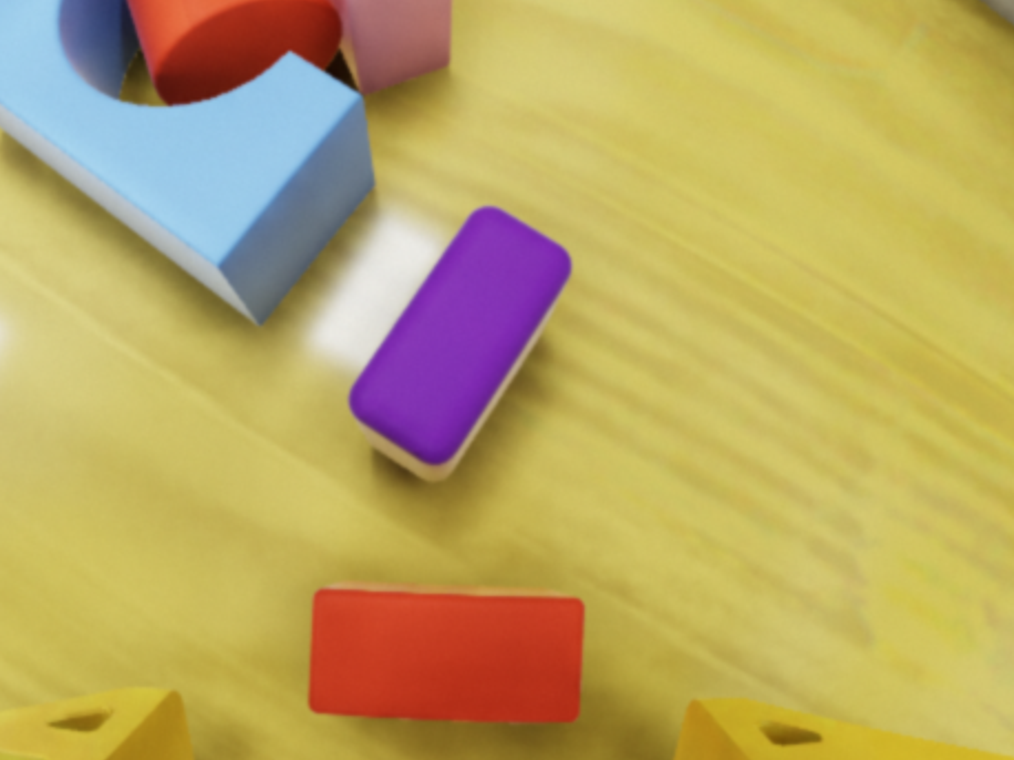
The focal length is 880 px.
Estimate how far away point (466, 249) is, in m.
0.10
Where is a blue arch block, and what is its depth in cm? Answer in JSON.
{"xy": [271, 185], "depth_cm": 10.2}
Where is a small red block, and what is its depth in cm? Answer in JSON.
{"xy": [443, 674], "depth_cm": 8.9}
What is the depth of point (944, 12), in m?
0.14
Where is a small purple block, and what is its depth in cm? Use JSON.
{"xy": [452, 324], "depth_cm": 9.7}
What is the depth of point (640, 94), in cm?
13.4
